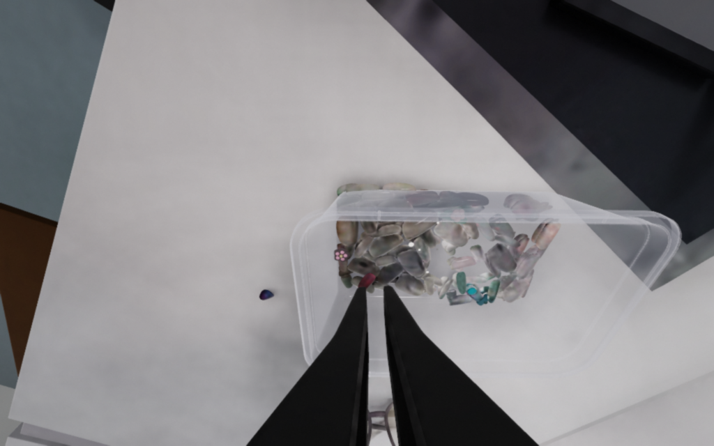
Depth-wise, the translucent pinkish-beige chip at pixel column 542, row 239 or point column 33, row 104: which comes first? The translucent pinkish-beige chip at pixel column 542, row 239.
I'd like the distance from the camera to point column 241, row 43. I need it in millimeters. 124 millimeters.
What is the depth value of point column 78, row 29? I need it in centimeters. 73.1 centimeters.
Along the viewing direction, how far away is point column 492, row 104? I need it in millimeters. 137 millimeters.
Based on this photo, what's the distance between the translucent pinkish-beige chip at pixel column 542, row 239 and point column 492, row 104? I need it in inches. 3.4 inches.
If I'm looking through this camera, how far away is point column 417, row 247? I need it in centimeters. 16.5 centimeters.
